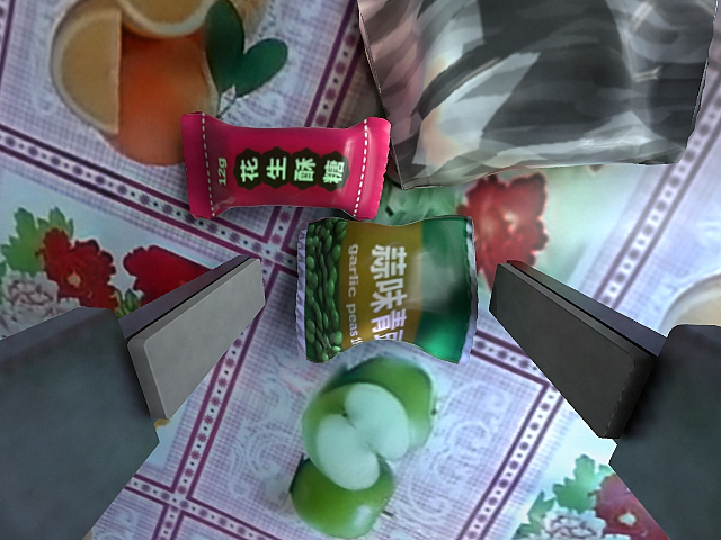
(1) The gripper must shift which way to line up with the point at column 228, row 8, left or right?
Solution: left
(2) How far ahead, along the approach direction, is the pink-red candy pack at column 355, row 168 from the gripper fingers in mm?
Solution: 7mm
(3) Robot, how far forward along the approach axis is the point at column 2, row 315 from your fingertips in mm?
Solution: 11mm
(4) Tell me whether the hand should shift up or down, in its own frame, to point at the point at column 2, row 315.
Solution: down
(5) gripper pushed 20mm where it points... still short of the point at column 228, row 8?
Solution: yes
